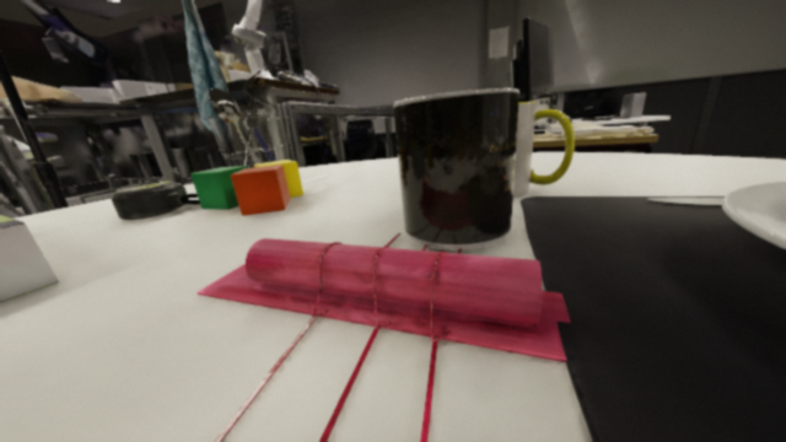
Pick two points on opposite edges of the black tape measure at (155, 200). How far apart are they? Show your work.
Physical size ≈ 4.2 cm
Endpoints: (152, 184), (158, 216)
Size in pixels = √((158 - 152)² + (216 - 184)²) = 33 px
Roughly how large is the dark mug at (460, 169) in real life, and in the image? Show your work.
Physical size ≈ 10.0 cm
Endpoints: (455, 92), (467, 248)
Size in pixels = √((467 - 455)² + (248 - 92)²) = 156 px
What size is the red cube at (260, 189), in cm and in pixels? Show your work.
Physical size ≈ 5.4 cm
Endpoints: (258, 167), (264, 212)
Size in pixels = √((264 - 258)² + (212 - 167)²) = 45 px
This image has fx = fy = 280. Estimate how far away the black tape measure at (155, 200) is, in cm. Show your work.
Depth = focal length · physical size / size in pixels = 280 · 4.2 / 33 = 35.6 cm
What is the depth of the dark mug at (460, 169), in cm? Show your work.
Depth = focal length · physical size / size in pixels = 280 · 10.0 / 156 = 17.9 cm
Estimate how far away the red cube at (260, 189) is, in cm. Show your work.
Depth = focal length · physical size / size in pixels = 280 · 5.4 / 45 = 33.6 cm
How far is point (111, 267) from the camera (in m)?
0.223
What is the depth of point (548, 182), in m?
0.299
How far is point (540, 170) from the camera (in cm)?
43.6
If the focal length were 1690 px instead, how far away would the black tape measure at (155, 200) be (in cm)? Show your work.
Depth = focal length · physical size / size in pixels = 1690 · 4.2 / 33 = 215.1 cm
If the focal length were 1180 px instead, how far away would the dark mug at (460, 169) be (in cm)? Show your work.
Depth = focal length · physical size / size in pixels = 1180 · 10.0 / 156 = 75.6 cm
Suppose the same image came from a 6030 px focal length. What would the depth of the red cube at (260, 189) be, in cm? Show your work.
Depth = focal length · physical size / size in pixels = 6030 · 5.4 / 45 = 723.6 cm
